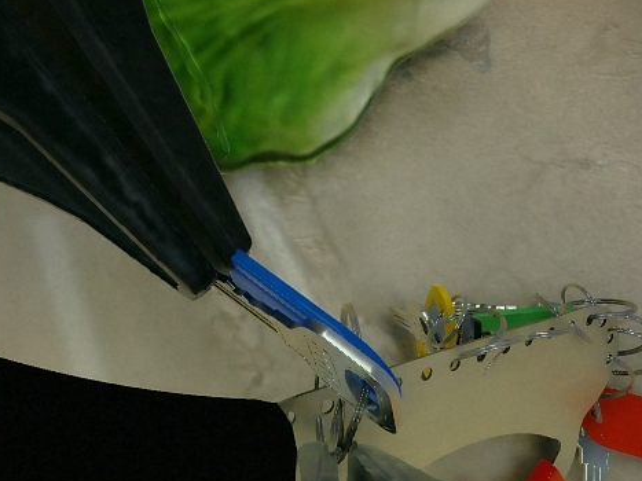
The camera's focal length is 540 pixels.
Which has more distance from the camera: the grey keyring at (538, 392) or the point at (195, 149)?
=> The grey keyring at (538, 392).
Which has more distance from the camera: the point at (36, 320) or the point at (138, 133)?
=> The point at (36, 320).
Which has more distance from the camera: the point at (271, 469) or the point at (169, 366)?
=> The point at (169, 366).
